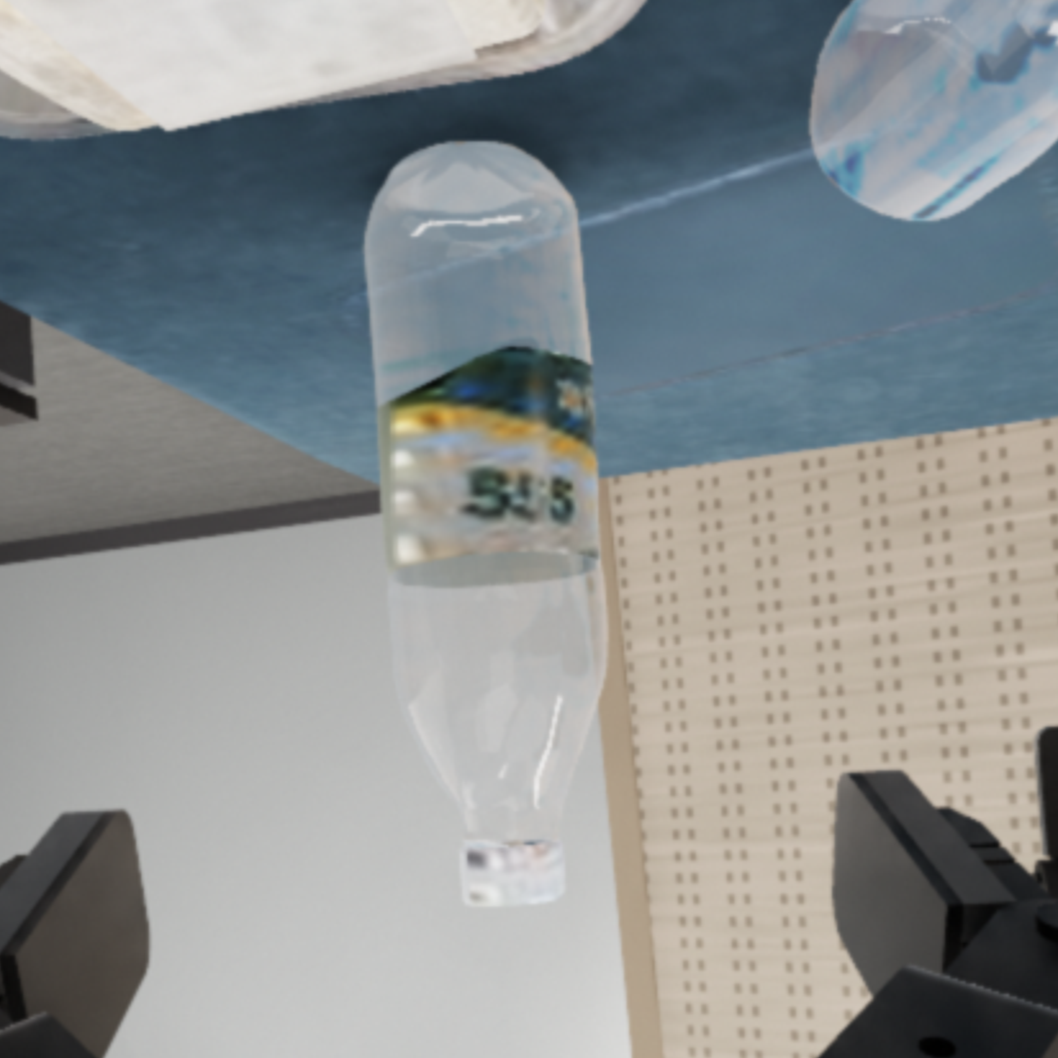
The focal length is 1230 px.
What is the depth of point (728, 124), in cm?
37.0
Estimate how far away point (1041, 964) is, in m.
0.102
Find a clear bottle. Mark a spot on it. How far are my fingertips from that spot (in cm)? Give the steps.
Where the fingertips would meet: at (489, 842), depth ≈ 15.7 cm
Clear bottle: at (522, 555), depth ≈ 35.0 cm
Forward = object depth − fingertip depth = 35.0 − 15.7 = 19.3 cm
Right of the fingertips ≈ 0.2 cm
Down from the fingertips ≈ -6.0 cm
Straight-line distance = √(forward² + right² + down²) = √(19.3² + 0.2² + (-6.0)²) = 20.2 cm
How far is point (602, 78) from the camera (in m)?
0.340
